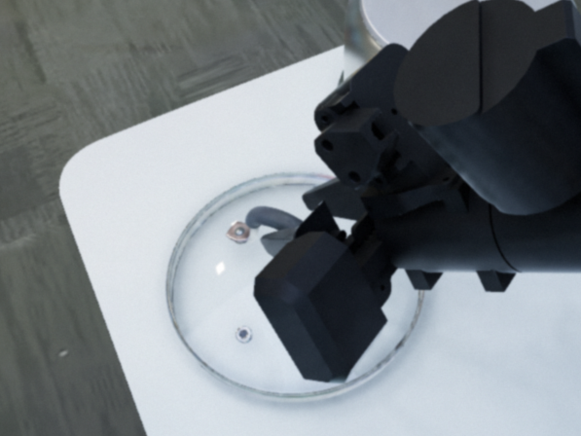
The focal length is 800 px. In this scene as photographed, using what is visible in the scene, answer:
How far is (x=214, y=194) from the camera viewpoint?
571 mm

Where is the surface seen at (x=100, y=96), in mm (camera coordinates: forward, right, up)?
(1475, -350, 224)

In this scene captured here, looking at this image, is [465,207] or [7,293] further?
[7,293]

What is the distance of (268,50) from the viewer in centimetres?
152.4

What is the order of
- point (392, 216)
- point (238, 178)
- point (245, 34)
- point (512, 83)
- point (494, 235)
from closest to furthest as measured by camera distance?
point (512, 83) → point (494, 235) → point (392, 216) → point (238, 178) → point (245, 34)

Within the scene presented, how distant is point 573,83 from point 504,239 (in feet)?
0.289

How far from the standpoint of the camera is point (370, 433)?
1.532ft

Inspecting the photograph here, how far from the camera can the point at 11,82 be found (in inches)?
59.29

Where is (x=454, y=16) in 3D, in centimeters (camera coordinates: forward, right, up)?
(29.1, 6.0, 7.4)

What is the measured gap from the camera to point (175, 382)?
49.1cm

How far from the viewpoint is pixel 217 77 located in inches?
58.63

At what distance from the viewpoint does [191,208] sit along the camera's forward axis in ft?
1.851

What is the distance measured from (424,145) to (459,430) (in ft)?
0.641

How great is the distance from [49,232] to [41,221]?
2.7cm

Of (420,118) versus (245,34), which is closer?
(420,118)

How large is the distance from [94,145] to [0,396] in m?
0.688

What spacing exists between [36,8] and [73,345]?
0.772 metres

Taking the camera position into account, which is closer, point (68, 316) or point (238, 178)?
point (238, 178)

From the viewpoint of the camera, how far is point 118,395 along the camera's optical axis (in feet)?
3.761

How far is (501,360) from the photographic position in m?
0.489

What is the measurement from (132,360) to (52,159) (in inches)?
38.18

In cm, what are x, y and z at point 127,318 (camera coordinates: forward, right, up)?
(51.7, -10.5, -6.5)

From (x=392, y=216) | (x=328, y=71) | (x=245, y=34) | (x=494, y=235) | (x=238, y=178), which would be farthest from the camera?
(x=245, y=34)
